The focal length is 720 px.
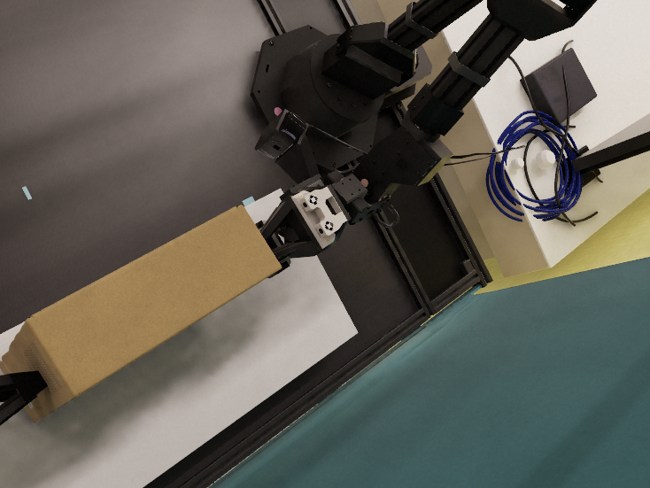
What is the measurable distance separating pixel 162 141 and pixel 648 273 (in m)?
0.601

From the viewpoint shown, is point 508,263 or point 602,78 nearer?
point 508,263

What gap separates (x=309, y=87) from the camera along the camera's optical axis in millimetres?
965

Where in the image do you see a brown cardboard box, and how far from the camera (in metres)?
(180, 268), 0.606 metres

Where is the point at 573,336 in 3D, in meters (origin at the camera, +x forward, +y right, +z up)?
(0.754, 0.255, -0.095)

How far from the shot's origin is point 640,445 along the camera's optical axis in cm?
50.0

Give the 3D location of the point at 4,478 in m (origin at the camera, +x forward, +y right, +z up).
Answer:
(0.684, -0.310, -0.227)

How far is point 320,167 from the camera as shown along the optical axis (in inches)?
40.64

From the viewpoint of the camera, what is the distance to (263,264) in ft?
2.120

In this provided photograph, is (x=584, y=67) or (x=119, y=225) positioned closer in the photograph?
(x=119, y=225)

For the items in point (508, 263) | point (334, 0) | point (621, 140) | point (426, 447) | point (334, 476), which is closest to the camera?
point (426, 447)

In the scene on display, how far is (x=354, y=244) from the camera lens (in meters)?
1.053

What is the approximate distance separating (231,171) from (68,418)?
39.2 cm

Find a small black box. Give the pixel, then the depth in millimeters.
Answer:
(579,84), 1446 millimeters

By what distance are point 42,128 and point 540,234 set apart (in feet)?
2.924

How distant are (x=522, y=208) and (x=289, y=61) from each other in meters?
0.553

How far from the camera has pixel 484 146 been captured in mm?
1352

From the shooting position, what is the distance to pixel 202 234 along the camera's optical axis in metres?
0.626

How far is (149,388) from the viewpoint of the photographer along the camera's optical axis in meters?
0.779
